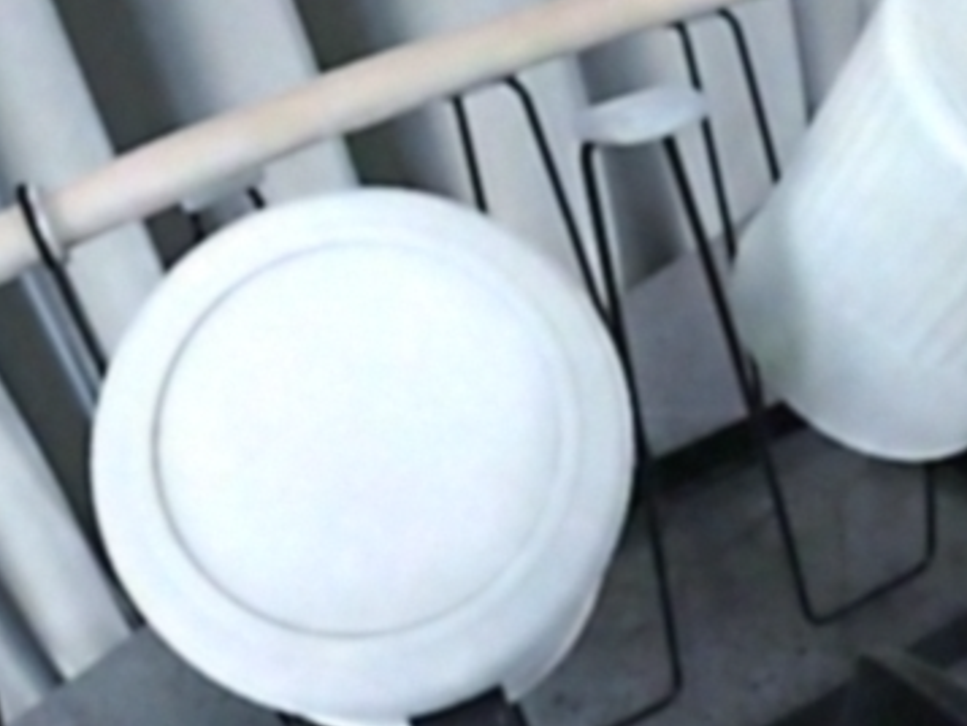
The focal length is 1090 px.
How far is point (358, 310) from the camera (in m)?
0.170
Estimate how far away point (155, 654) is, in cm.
38.1
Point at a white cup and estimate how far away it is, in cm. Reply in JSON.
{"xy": [356, 513], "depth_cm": 16.4}
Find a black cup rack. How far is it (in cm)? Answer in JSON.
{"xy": [372, 96], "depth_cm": 21.2}
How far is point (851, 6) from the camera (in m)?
0.574
